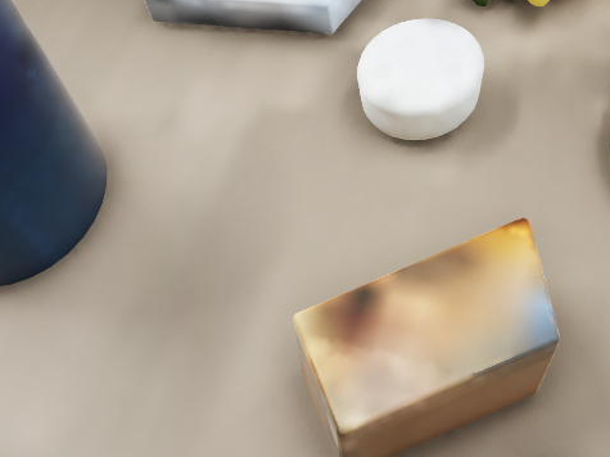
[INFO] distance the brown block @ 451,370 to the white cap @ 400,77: 11.4 cm
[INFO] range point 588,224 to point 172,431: 14.8 cm
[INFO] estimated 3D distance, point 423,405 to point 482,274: 3.9 cm
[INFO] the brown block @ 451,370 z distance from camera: 20.5 cm
